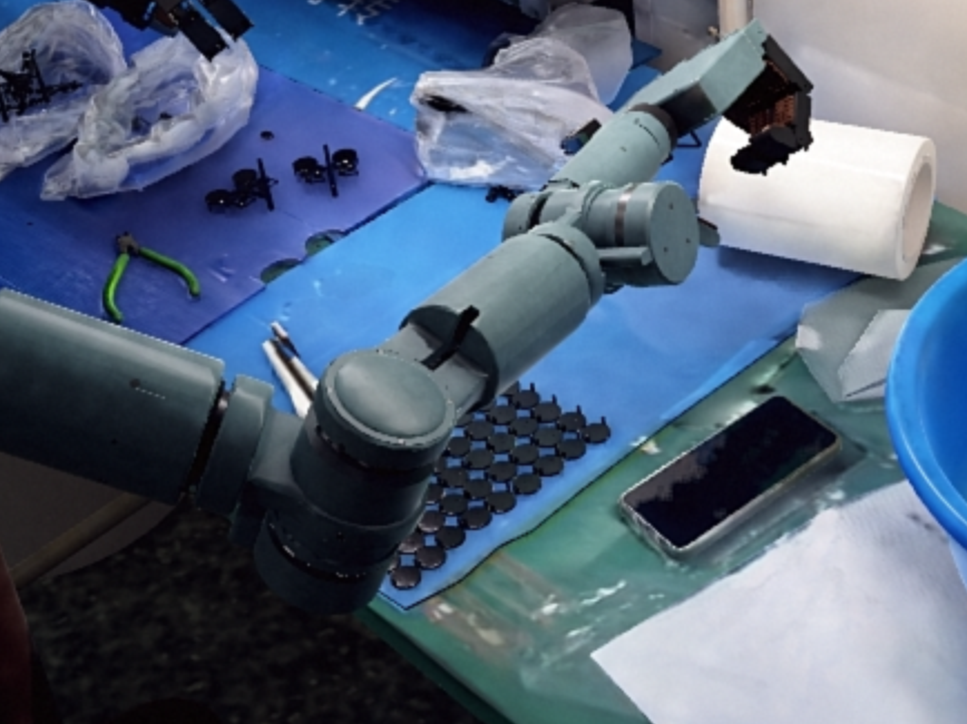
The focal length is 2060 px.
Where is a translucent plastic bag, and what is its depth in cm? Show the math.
Location: (134, 110)
Edge pixels: (47, 170), (253, 59)
Span in the image = √((253 − 47)² + (170 − 59)²) = 234 px
True span ≈ 21.2 cm
Distance from the camera = focal length × true span ÷ span in the image = 2060 × 21.2 ÷ 234 = 186.6 cm
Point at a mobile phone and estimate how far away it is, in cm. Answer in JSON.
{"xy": [785, 448], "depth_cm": 150.0}
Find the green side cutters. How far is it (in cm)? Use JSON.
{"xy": [154, 257], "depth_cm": 173.7}
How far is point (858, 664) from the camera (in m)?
1.35
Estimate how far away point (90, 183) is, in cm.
182.9
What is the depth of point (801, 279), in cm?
166.8
